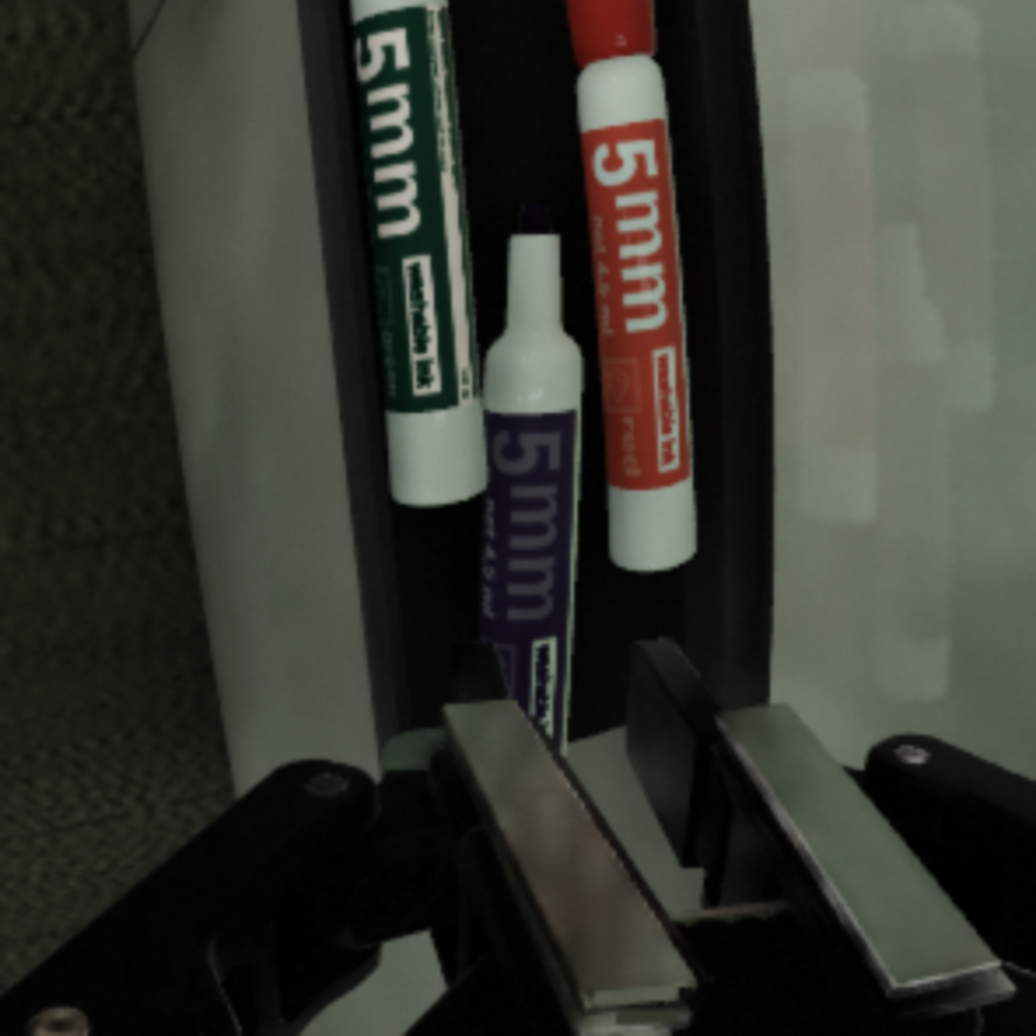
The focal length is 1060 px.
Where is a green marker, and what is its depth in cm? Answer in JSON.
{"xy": [435, 337], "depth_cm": 16.5}
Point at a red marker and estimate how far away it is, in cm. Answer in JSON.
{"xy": [635, 355], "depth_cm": 18.0}
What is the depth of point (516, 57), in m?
0.175
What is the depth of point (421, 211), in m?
0.159
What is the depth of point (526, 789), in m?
0.106
